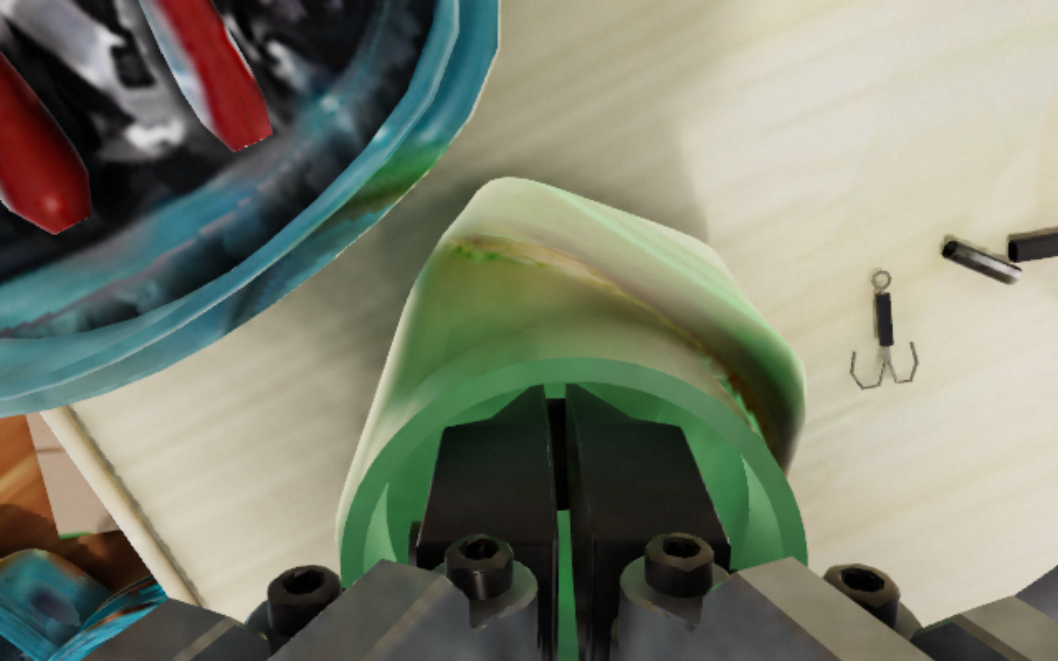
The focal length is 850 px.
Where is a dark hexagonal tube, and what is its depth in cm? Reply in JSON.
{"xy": [961, 253], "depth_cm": 18.3}
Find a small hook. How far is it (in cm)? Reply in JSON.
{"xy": [885, 339], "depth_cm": 19.0}
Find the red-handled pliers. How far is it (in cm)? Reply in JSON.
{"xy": [181, 42], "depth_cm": 11.5}
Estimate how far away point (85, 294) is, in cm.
14.0
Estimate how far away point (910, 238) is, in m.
0.188
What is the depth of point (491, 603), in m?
0.064
